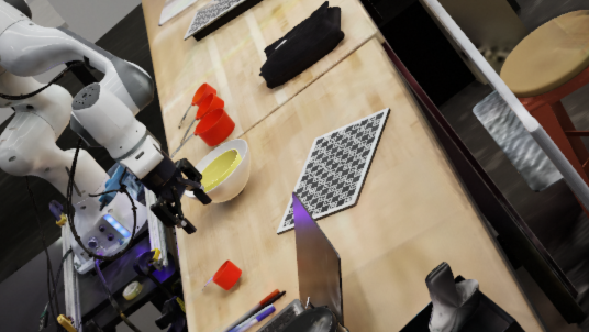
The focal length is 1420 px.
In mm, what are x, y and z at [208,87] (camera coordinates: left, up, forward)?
(218, 198, 3568)

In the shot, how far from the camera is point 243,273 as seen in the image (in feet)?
9.16

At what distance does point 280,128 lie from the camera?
320.6 cm

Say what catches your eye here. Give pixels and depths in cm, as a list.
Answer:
- small red measuring cup (226, 281): 275.0 cm
- checkered board (232, 3): 395.6 cm
- black folded cloth (280, 58): 338.7 cm

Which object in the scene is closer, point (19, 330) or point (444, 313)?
point (444, 313)

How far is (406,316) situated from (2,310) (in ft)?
5.13

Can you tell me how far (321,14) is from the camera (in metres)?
3.43

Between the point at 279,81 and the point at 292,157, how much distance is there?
37.7 centimetres

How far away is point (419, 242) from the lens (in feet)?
8.09

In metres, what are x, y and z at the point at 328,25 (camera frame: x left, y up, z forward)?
(-0.080, 0.333, 3.368)

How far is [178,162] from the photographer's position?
2.85m

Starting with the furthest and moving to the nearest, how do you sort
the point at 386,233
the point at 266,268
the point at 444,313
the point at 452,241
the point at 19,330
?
the point at 19,330 → the point at 266,268 → the point at 386,233 → the point at 452,241 → the point at 444,313

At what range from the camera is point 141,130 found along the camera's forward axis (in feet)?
8.97

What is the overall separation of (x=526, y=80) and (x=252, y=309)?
92.6 centimetres

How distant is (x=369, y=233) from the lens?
2597 millimetres

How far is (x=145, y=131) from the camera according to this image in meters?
2.74

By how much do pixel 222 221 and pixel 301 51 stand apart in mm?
540

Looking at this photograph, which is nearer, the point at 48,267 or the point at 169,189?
the point at 169,189
